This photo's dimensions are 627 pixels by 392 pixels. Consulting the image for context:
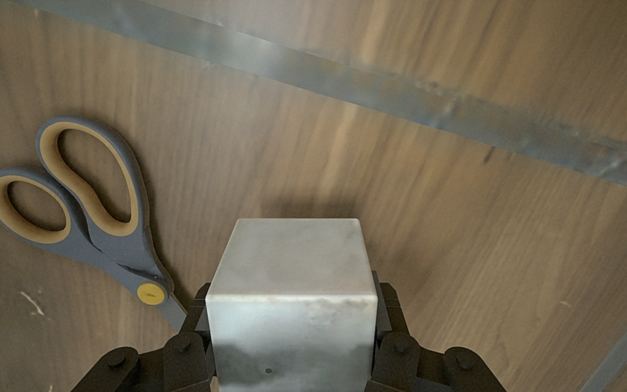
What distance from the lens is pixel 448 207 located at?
0.213 metres

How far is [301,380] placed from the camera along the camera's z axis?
0.125 meters

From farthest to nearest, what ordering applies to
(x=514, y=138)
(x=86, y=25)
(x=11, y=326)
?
(x=11, y=326) > (x=514, y=138) > (x=86, y=25)

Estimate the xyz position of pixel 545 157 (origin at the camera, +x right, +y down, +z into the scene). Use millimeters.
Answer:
(129, -22, 200)

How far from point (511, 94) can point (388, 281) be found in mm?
130

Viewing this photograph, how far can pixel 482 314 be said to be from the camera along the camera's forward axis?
0.810 ft

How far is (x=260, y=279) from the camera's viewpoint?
0.390 ft

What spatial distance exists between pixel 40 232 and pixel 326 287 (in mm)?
187

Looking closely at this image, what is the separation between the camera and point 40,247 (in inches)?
8.17

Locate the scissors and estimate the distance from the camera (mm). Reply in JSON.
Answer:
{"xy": [153, 287], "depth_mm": 215}

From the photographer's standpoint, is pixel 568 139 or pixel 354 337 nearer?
pixel 354 337

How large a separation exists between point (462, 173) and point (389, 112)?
0.056 m

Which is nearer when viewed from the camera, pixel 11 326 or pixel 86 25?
pixel 86 25

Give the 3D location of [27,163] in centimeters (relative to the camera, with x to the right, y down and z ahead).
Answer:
(-15.8, -1.8, 19.9)

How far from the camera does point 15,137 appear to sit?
0.193 metres

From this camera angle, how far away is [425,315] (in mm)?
247

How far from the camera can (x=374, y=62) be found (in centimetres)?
17.9

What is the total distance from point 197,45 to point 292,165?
7.6 centimetres
